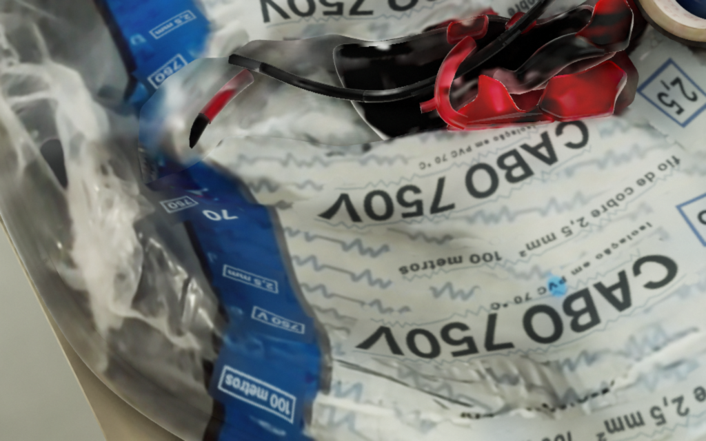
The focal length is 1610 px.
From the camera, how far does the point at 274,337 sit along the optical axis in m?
0.362

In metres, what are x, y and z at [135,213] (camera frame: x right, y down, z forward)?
(-0.050, -0.002, 0.367)

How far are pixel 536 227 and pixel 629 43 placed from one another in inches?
2.24

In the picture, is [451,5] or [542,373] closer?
[542,373]

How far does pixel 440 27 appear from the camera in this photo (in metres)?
0.425

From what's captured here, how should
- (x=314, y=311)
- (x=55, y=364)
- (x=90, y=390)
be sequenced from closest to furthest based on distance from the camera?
(x=314, y=311), (x=90, y=390), (x=55, y=364)

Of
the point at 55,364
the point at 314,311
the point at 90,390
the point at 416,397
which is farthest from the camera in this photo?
the point at 55,364

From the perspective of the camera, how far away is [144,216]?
36.7 cm

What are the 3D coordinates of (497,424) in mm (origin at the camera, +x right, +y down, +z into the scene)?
(32, 44, 350)

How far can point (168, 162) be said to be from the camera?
1.297 ft

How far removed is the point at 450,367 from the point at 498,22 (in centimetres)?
9.9

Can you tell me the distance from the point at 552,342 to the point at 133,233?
0.099 meters

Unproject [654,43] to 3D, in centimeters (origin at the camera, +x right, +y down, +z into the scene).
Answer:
(7.6, -4.5, 40.4)

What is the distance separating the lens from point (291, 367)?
0.358 metres

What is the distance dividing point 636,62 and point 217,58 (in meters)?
0.109

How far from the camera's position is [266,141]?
40.6cm

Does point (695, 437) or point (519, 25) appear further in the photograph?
point (519, 25)

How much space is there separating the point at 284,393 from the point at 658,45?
13.2 centimetres

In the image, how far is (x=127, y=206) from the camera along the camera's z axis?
1.205 ft

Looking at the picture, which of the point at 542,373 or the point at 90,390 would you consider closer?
the point at 542,373

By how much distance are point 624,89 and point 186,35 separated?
0.371 feet

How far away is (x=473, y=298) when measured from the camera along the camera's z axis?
0.377 m

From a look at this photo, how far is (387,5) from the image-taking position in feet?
1.355
